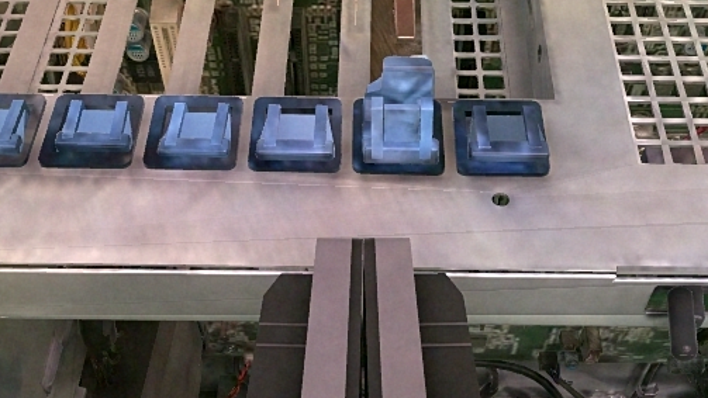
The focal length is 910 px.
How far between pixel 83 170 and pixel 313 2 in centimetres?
14.5

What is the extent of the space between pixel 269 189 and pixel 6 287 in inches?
2.01

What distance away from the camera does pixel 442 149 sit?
0.178 metres

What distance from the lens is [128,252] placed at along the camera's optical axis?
164mm

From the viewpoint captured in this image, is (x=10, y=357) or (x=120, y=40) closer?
(x=120, y=40)

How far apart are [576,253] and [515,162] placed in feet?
0.075

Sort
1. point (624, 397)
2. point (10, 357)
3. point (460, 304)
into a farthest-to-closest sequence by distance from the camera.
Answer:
point (624, 397)
point (10, 357)
point (460, 304)

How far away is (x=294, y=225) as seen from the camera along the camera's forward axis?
0.168 metres

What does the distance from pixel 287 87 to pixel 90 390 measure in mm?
137

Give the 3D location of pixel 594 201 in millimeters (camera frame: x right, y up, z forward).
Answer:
(45, -1, 171)

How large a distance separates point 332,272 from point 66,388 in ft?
0.792

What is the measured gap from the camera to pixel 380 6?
9.46 inches

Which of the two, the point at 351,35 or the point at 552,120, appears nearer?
the point at 552,120

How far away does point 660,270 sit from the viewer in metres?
0.160

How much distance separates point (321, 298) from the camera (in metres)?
0.118

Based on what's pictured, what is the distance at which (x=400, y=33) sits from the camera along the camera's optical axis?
23.1 cm

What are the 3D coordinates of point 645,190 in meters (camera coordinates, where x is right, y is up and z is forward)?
(0.055, 0.002, 0.172)

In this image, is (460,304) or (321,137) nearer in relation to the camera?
(460,304)

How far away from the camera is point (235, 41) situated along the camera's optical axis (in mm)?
303

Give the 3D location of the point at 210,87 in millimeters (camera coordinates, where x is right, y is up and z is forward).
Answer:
(-53, 41, 335)

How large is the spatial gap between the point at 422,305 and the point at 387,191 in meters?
0.052

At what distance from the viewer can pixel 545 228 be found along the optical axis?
167 mm

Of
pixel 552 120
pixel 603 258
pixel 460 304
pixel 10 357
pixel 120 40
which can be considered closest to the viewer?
pixel 460 304
